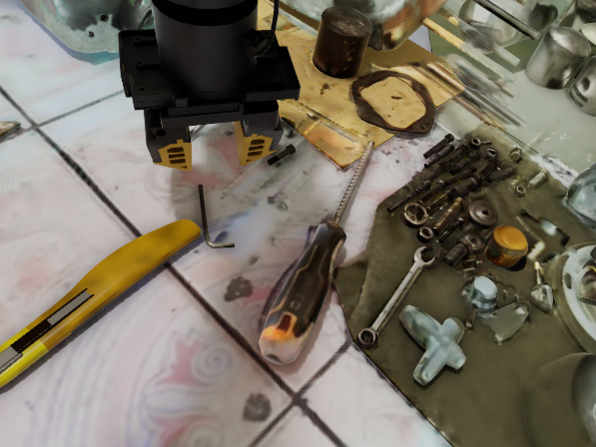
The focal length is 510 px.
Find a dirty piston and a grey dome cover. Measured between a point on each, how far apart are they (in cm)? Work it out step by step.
Dirty piston: at (344, 55), depth: about 51.0 cm
Grey dome cover: at (594, 416), depth: about 30.9 cm
Offset in the image plane: about 31.4 cm
Depth offset = 51.0 - 30.9 = 20.1 cm
Straight-line distance = sqrt(offset in the image plane^2 + depth offset^2) = sqrt(31.4^2 + 20.1^2) = 37.3 cm
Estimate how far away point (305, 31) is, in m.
0.574
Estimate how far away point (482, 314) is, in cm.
39.1
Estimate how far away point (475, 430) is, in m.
0.334
